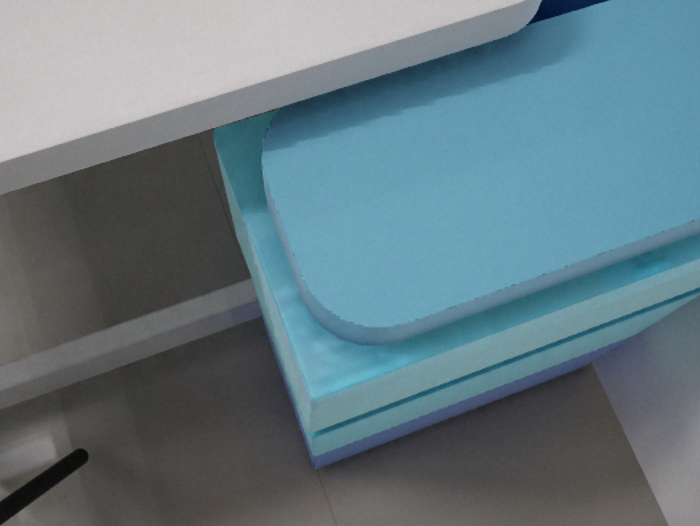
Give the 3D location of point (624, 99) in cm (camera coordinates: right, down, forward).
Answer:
(13.6, -8.1, 38.9)

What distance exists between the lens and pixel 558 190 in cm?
37.2

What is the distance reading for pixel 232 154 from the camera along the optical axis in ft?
1.347

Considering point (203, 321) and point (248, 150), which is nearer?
point (248, 150)

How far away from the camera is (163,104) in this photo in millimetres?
329

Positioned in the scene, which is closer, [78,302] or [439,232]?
[439,232]

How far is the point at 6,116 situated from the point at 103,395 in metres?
0.539

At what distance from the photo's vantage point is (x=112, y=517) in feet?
2.545

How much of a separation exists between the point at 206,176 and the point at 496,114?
56.5 centimetres

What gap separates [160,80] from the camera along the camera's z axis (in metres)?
0.332

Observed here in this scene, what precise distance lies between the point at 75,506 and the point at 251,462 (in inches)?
6.97

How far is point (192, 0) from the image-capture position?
0.345 m

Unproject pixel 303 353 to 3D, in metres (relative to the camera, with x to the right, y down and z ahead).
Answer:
(-0.023, 0.043, 0.380)

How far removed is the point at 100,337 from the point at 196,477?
172mm

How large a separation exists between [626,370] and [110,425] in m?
0.520

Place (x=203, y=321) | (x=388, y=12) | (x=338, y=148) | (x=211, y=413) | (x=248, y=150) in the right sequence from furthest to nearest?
(x=211, y=413)
(x=203, y=321)
(x=248, y=150)
(x=338, y=148)
(x=388, y=12)

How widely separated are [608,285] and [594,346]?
0.274m

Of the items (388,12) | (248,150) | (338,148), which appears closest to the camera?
(388,12)

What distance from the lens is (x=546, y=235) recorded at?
36.4 centimetres

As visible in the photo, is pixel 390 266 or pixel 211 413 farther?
pixel 211 413

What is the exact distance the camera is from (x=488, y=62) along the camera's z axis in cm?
39.2

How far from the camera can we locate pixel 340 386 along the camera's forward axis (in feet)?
1.234

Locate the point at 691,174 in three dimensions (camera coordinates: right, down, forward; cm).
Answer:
(16.4, -4.3, 37.9)
